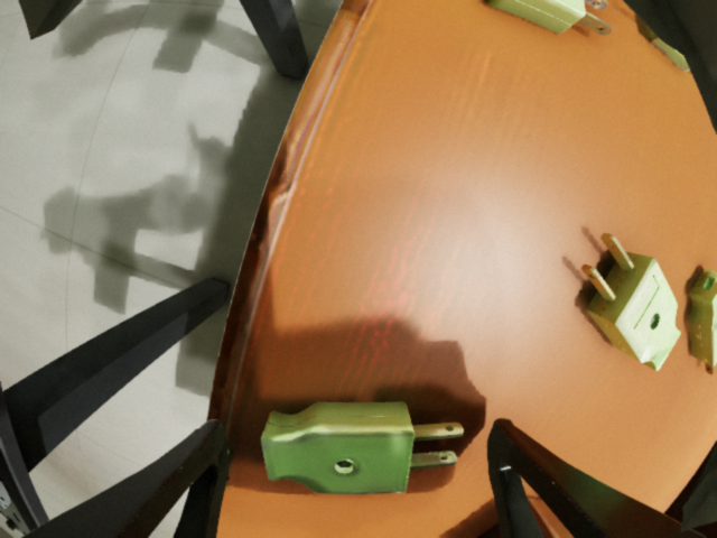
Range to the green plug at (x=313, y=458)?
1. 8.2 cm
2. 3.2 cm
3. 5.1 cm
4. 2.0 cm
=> 1
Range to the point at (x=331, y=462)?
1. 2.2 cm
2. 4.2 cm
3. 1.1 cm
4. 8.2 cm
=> 4
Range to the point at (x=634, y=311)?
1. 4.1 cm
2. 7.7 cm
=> 2
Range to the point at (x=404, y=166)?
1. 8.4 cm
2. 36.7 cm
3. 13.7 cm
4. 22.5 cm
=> 1
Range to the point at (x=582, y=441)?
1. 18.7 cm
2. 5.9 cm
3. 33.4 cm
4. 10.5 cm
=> 4
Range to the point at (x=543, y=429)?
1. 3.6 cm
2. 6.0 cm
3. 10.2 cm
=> 3
